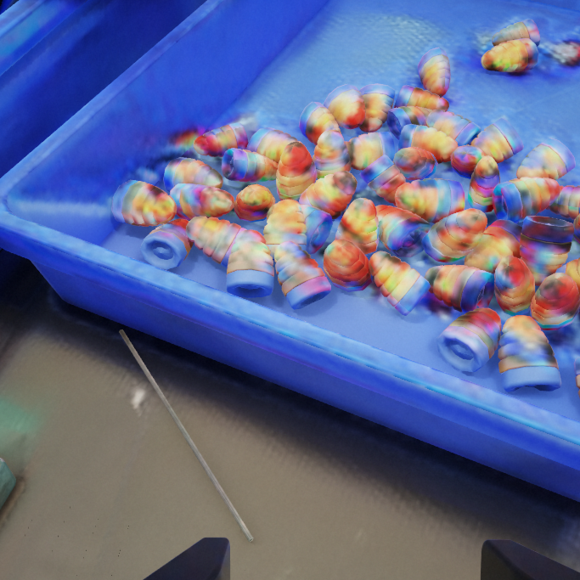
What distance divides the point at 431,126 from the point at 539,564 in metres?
0.383

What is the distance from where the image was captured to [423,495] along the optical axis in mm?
291

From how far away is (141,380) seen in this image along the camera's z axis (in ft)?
1.077

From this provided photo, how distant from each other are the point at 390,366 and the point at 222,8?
29.9cm

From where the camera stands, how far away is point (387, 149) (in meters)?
0.420

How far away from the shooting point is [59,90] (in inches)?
15.33

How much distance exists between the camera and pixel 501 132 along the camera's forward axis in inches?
16.83

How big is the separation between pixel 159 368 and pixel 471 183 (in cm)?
21.4

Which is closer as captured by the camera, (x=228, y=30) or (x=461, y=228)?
(x=461, y=228)

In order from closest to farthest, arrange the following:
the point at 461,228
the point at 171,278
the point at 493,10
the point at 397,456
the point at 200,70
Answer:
1. the point at 171,278
2. the point at 397,456
3. the point at 461,228
4. the point at 200,70
5. the point at 493,10

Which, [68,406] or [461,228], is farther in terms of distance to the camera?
[461,228]

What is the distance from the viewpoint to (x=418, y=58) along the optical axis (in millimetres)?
530

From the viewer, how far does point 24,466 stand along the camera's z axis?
297 mm

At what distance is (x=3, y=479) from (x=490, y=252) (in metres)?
0.264

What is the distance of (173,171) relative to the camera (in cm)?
40.6

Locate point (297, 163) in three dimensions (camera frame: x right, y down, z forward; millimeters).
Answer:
(4, -74, 388)

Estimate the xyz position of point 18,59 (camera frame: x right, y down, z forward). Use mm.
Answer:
(-134, -114, 328)

